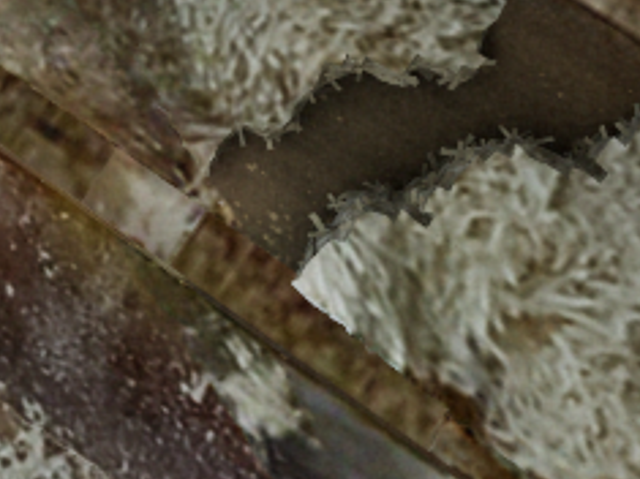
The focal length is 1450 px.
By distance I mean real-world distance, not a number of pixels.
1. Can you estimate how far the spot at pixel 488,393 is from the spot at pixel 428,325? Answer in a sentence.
The vector from the spot at pixel 428,325 to the spot at pixel 488,393 has a length of 4.0 centimeters.
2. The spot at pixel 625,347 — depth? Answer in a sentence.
The estimated depth of the spot at pixel 625,347 from the camera is 62.6 centimeters.
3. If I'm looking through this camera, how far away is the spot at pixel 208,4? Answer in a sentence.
The range from the camera to the spot at pixel 208,4 is 63.1 centimeters.
